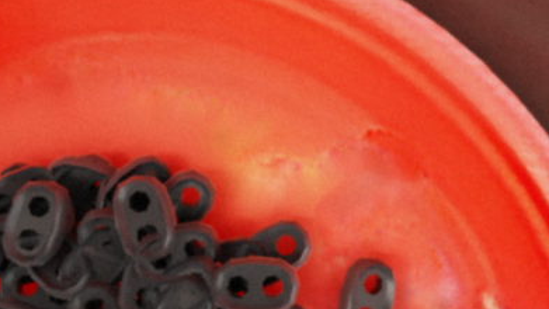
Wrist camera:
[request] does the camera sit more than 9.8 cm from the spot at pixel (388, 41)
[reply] yes
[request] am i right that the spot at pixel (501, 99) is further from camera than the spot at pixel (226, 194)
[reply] no
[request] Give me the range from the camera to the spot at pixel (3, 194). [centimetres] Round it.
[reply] 15
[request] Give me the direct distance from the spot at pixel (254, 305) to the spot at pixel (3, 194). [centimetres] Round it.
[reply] 7
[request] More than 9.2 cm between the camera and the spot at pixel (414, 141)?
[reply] yes
